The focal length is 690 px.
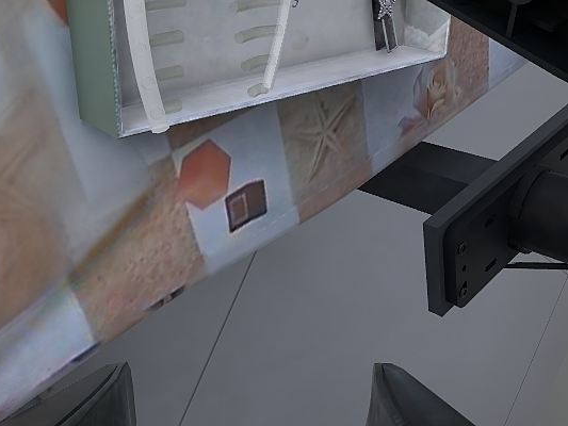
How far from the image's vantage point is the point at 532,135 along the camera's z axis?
545 millimetres

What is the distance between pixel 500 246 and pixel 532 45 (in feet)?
1.349

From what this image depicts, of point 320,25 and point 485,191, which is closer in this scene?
point 320,25

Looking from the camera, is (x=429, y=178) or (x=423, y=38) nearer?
(x=423, y=38)

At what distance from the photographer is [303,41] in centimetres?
34.1

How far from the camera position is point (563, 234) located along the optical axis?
1.590 ft

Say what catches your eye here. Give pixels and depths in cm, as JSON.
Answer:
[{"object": "silver star hair clip", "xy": [383, 17], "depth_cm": 36.9}]

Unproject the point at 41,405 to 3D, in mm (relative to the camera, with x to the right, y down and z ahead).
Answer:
(-28, 22, 78)

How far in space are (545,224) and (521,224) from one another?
0.059 feet

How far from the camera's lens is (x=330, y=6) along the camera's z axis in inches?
13.71

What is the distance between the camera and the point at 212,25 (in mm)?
296

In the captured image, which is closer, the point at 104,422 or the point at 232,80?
the point at 104,422

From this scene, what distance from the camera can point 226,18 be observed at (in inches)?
11.84

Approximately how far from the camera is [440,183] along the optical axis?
1.830 ft

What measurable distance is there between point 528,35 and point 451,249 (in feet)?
1.151

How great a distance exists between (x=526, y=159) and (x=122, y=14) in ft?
1.194

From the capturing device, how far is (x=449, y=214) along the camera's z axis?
18.63 inches

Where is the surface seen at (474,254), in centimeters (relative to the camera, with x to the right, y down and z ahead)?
(13.6, 2.9, 49.0)
